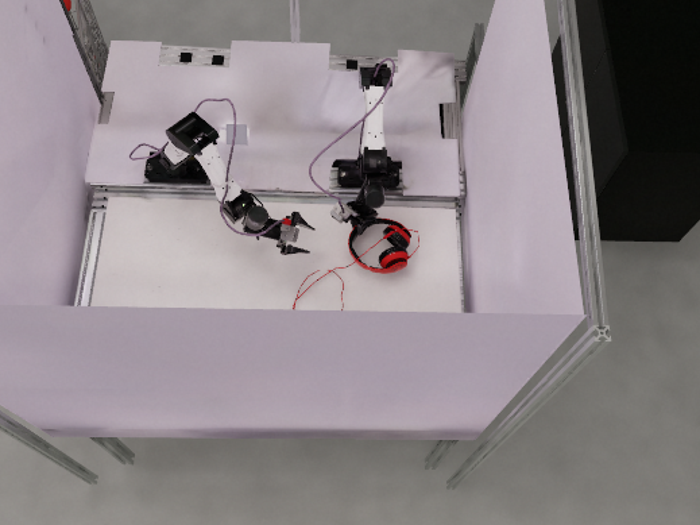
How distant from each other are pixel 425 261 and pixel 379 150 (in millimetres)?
398

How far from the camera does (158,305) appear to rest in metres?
2.318

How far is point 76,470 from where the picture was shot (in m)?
2.578

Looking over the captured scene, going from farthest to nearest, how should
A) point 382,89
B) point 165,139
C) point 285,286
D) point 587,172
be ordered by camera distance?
point 165,139 > point 285,286 > point 382,89 > point 587,172

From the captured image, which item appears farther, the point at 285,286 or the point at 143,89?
the point at 143,89

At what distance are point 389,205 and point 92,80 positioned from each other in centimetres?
102.9

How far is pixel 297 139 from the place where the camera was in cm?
257.9

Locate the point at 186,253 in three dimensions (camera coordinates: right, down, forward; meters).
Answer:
(-0.499, -0.029, 2.393)

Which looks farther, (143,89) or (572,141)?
(143,89)

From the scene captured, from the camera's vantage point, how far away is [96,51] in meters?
3.030

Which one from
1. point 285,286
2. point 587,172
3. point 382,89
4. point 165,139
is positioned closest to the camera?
point 587,172

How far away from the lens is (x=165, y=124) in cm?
258.3

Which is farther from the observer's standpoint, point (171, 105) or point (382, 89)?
point (171, 105)

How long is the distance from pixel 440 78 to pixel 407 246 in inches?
27.30

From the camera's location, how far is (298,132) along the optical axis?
102.00 inches

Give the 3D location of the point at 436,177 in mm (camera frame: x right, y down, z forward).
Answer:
(284, -279, 2539)

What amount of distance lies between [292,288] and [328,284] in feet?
0.364

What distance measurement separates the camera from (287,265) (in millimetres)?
2389

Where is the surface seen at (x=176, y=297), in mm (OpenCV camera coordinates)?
(-518, 104, 2331)

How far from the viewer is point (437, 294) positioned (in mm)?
2366

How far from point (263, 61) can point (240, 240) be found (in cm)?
69.9

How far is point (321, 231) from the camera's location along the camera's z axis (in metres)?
2.442

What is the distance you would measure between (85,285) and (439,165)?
117.3 centimetres
